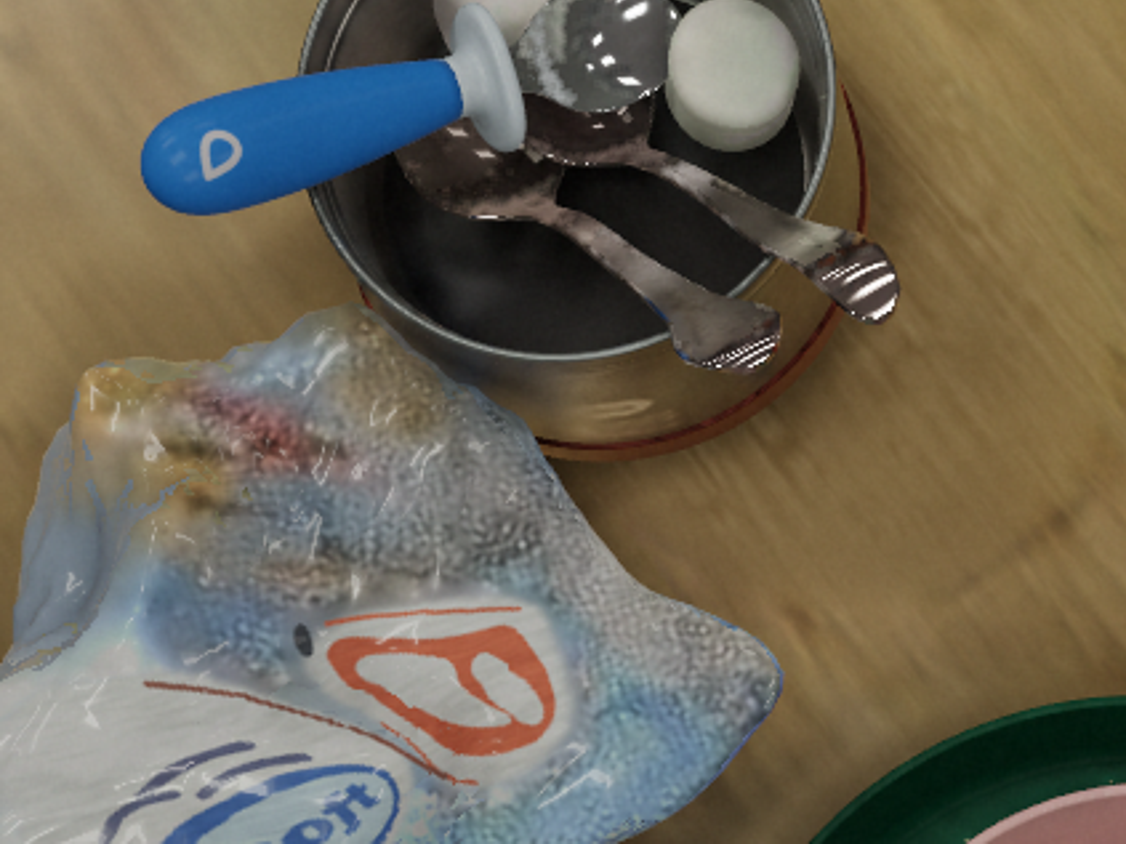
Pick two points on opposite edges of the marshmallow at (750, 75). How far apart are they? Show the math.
Physical size ≈ 2.8 cm
Edge pixels: (668, 68), (798, 80)
Size in the image = √((798 - 668)² + (80 - 68)²) = 131 px
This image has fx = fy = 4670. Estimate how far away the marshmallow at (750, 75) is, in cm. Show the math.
Depth = focal length · physical size / size in the image = 4670 · 2.8 / 131 = 99.8 cm
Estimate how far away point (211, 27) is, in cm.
107.1
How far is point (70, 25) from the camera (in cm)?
107.5
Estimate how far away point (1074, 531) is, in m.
1.021
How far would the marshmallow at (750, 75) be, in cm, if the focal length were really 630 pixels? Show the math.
Depth = focal length · physical size / size in the image = 630 · 2.8 / 131 = 13.5 cm
